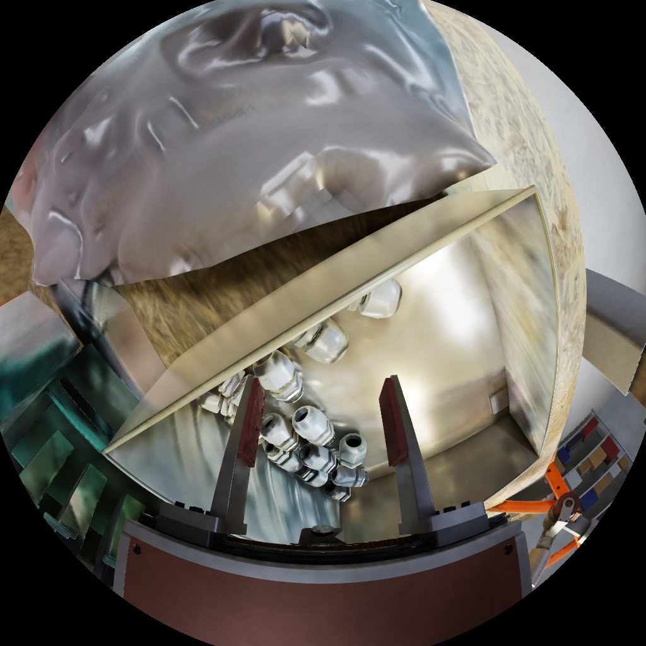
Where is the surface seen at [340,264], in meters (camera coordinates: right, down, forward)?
(0.010, -0.031, 0.123)

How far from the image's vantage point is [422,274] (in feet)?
0.554

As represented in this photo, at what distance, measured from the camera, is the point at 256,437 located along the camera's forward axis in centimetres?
10.5

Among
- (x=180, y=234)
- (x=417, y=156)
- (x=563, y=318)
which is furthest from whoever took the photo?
(x=563, y=318)

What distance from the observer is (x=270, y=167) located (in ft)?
0.312

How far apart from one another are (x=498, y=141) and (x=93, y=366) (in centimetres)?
41.3

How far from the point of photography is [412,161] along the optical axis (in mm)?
85

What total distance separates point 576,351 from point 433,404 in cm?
26.9

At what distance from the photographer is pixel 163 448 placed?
0.142m

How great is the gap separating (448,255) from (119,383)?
12.49 inches

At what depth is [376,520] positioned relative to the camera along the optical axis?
0.771 feet

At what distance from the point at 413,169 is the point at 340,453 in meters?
0.255

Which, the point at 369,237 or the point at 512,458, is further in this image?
the point at 512,458

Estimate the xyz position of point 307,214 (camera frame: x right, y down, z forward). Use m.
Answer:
(-0.008, -0.053, 0.107)

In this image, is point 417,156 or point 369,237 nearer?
point 417,156

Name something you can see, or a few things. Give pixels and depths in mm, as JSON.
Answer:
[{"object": "gland", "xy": [322, 454], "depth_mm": 233}, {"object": "grey fitting", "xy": [348, 455], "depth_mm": 219}]

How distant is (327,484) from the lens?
287mm

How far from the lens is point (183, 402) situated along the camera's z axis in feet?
0.265
